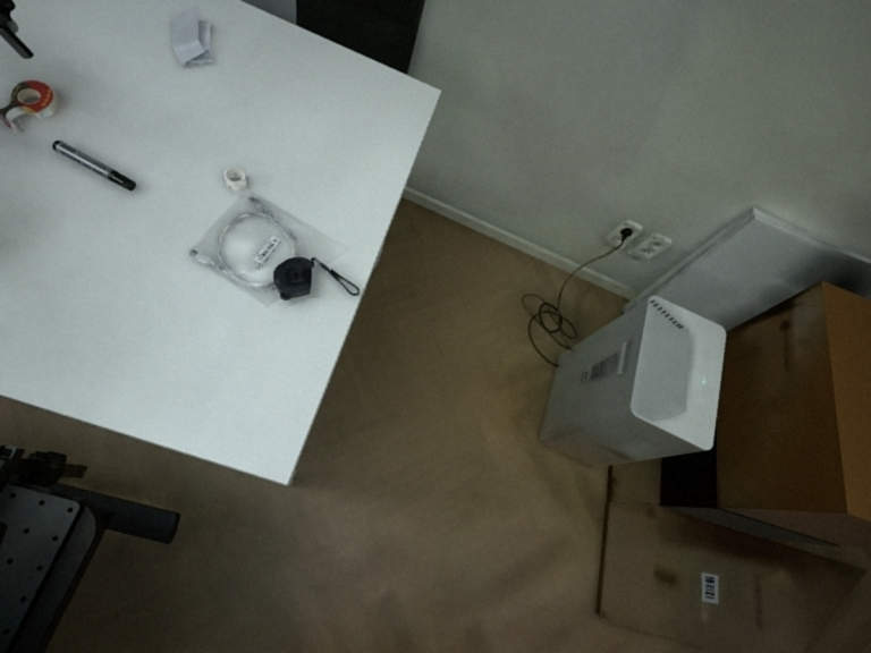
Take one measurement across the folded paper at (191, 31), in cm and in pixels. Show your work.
Physical size ≈ 10.1 cm
Edge pixels: (190, 9), (194, 64)
Size in pixels = √((194 − 190)² + (64 − 9)²) = 55 px
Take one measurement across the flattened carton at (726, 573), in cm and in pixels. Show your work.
Physical size ≈ 37.5 cm
Edge pixels: (707, 647), (738, 530)
Size in pixels = √((738 − 707)² + (647 − 530)²) = 121 px
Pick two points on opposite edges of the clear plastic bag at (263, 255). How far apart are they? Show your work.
Physical size ≈ 14.9 cm
Edge pixels: (241, 289), (292, 214)
Size in pixels = √((292 − 241)² + (289 − 214)²) = 91 px
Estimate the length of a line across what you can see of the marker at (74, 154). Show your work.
Physical size ≈ 9.0 cm
Edge pixels: (53, 143), (108, 173)
Size in pixels = √((108 − 53)² + (173 − 143)²) = 63 px
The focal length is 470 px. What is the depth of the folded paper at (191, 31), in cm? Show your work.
Depth = focal length × physical size / size in pixels = 470 × 10.1 / 55 = 86.3 cm
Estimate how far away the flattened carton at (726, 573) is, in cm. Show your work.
Depth = focal length × physical size / size in pixels = 470 × 37.5 / 121 = 145.7 cm
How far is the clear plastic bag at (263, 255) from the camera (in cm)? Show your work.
Depth = focal length × physical size / size in pixels = 470 × 14.9 / 91 = 77.0 cm
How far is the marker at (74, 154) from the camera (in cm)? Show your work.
Depth = focal length × physical size / size in pixels = 470 × 9.0 / 63 = 67.1 cm
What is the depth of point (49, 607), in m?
0.51
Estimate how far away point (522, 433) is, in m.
1.52
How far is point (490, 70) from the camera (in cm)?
120.4
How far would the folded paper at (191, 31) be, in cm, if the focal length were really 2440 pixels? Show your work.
Depth = focal length × physical size / size in pixels = 2440 × 10.1 / 55 = 448.1 cm
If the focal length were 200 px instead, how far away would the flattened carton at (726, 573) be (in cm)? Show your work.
Depth = focal length × physical size / size in pixels = 200 × 37.5 / 121 = 62.0 cm
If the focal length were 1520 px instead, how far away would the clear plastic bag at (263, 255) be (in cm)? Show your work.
Depth = focal length × physical size / size in pixels = 1520 × 14.9 / 91 = 248.9 cm
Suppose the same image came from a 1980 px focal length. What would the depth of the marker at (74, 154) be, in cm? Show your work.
Depth = focal length × physical size / size in pixels = 1980 × 9.0 / 63 = 282.9 cm
